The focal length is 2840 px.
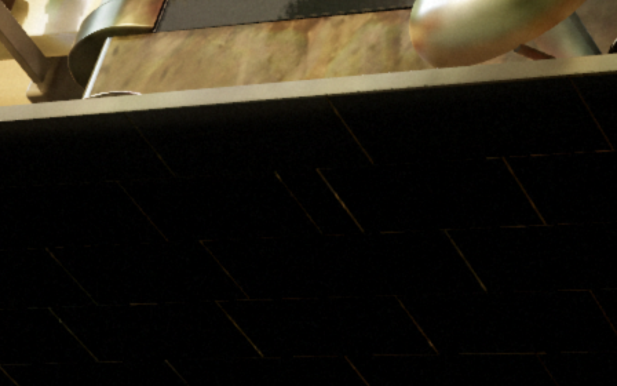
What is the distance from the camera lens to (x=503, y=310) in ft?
4.280

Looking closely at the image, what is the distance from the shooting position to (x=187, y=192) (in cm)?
129.7

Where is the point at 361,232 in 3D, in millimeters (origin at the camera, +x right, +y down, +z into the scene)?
(24, 18, 1283)

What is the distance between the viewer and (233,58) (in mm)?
1705

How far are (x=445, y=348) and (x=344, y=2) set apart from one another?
0.390 m

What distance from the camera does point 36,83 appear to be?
1.988 meters

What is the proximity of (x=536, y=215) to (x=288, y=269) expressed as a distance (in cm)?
14.6

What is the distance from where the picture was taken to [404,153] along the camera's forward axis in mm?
1223

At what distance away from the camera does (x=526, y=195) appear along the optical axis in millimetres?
1224

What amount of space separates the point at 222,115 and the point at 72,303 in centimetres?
21.4

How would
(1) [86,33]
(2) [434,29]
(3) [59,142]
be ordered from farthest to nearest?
(1) [86,33] → (3) [59,142] → (2) [434,29]

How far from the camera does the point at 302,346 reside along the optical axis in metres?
1.385

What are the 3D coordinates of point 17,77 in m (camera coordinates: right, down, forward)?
(-0.339, -0.134, 3.317)

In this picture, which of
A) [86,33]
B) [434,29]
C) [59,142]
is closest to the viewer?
[434,29]

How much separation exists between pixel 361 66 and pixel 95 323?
0.296 meters

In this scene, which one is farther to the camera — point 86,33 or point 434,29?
point 86,33

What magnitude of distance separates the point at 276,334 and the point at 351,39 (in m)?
0.328

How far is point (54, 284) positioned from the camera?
4.606ft

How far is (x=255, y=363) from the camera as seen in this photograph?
1412 mm

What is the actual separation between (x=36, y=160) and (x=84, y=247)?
0.070 meters

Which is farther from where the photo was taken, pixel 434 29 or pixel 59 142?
pixel 59 142

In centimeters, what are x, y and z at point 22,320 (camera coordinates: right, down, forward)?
(-14.5, 6.5, 144.5)
